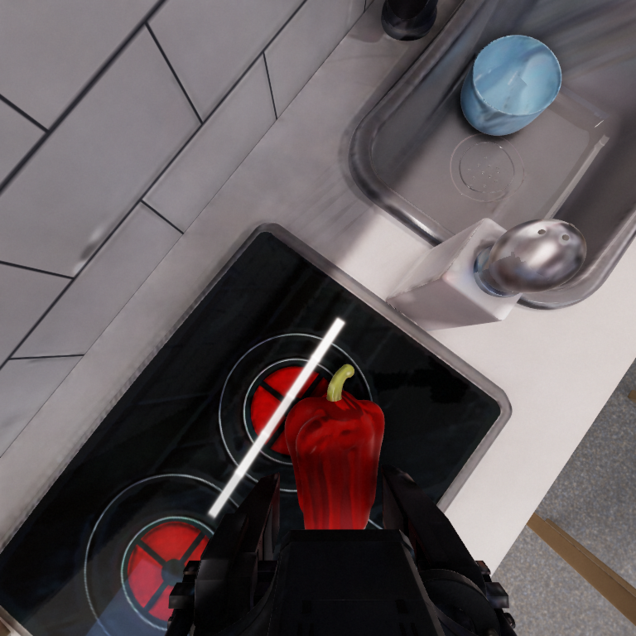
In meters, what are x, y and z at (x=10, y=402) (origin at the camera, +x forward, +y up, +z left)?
(0.129, -0.049, 0.178)

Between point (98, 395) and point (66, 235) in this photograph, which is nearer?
point (66, 235)

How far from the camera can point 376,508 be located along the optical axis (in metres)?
0.14

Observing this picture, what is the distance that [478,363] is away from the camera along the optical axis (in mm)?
147

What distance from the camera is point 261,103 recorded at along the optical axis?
14.2 centimetres

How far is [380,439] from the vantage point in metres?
0.11

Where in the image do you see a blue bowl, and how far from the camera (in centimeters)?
[506,99], 22.3 centimeters

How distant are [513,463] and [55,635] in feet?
0.99

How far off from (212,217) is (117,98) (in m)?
0.07

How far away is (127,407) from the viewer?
0.14 m

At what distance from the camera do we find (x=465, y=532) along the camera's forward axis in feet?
0.46

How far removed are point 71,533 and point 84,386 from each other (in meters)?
0.09

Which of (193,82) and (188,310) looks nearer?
(193,82)

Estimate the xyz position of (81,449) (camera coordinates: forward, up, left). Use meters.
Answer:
(0.142, -0.084, 0.152)

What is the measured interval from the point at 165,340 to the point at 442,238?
0.20 meters

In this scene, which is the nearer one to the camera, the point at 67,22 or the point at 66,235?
the point at 67,22

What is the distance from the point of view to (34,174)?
8.2cm

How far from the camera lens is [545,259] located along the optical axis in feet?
0.22

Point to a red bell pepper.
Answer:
[331,474]

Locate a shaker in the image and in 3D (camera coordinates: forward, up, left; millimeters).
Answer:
[479, 282], at (86, 14, -63)
